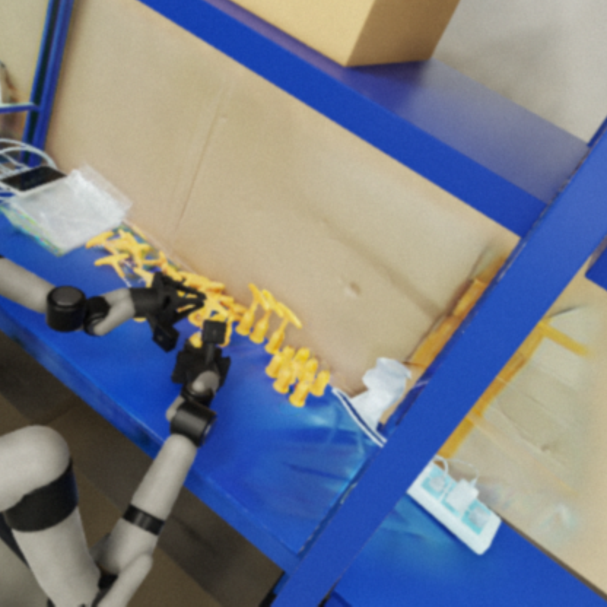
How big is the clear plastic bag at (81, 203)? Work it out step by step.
Physical size ≈ 24.9 cm
Opposite edges: (23, 233), (115, 187)
Size in the image = √((115 − 23)² + (233 − 187)²) = 103 px
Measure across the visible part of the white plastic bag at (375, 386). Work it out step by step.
Physical size ≈ 8.6 cm
Opposite edges: (363, 377), (396, 402)
Size in the image = √((396 − 363)² + (402 − 377)²) = 41 px
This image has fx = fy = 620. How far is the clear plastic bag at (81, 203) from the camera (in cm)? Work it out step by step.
Depth = focal length × physical size ÷ size in the image = 620 × 24.9 ÷ 103 = 149.9 cm
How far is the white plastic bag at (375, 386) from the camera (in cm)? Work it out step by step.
Depth = focal length × physical size ÷ size in the image = 620 × 8.6 ÷ 41 = 130.0 cm
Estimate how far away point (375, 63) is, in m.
0.853
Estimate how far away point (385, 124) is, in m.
0.705
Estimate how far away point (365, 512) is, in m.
0.835
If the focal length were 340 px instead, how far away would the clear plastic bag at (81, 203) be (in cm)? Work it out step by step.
Depth = focal length × physical size ÷ size in the image = 340 × 24.9 ÷ 103 = 82.2 cm
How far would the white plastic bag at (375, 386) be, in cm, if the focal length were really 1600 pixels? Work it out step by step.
Depth = focal length × physical size ÷ size in the image = 1600 × 8.6 ÷ 41 = 335.6 cm
